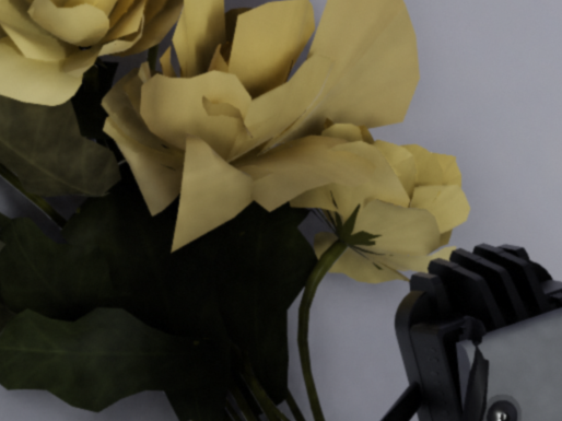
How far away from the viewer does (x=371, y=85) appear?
911mm

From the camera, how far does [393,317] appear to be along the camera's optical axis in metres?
0.950

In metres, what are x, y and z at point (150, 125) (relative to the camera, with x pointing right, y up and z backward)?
(-0.031, 0.020, -0.884)

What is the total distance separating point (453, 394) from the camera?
75.8 centimetres

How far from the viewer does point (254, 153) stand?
0.894 meters

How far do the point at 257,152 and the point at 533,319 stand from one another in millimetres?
155

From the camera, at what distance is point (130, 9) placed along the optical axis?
90.4 cm

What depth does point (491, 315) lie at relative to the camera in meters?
0.755

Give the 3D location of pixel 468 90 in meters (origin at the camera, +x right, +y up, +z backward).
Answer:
(0.049, 0.031, -0.975)

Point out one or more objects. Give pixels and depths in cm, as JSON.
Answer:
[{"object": "yellow flowers", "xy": [206, 249], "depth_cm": 89.7}]

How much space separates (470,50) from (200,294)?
122 millimetres

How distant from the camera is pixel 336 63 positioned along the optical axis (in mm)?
892

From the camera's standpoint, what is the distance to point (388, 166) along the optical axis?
0.880m
